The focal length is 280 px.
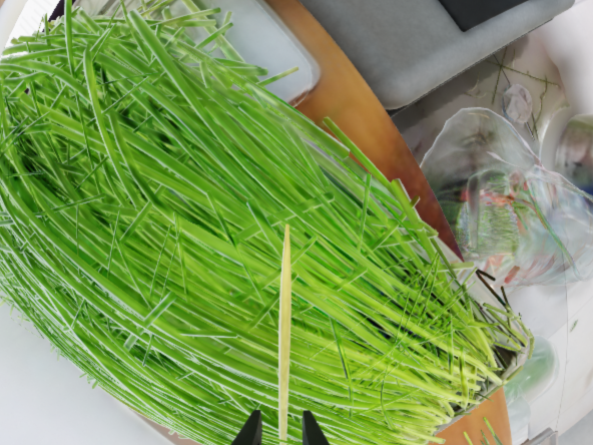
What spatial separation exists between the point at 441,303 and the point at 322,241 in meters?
0.09

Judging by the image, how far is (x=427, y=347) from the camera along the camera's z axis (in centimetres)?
14.4

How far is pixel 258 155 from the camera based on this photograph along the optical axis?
0.384ft

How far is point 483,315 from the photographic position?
0.475 ft

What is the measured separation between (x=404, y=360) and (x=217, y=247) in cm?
11.3

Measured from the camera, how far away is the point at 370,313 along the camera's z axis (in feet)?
0.41

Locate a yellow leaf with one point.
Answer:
(282,392)

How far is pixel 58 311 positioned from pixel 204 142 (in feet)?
0.40

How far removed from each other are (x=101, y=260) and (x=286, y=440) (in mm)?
149

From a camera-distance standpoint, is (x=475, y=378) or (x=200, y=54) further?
(x=475, y=378)

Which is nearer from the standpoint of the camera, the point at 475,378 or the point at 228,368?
the point at 228,368

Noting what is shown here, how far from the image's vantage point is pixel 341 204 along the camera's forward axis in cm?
12.5

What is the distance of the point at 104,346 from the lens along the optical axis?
4.42 inches

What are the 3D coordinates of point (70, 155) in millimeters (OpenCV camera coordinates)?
(-119, -35, 111)

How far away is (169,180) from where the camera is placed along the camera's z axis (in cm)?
11.2

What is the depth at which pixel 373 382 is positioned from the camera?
0.440 ft

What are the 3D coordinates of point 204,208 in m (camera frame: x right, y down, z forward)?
(-0.040, -0.006, 0.118)

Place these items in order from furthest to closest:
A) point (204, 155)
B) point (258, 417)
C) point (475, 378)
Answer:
1. point (475, 378)
2. point (204, 155)
3. point (258, 417)
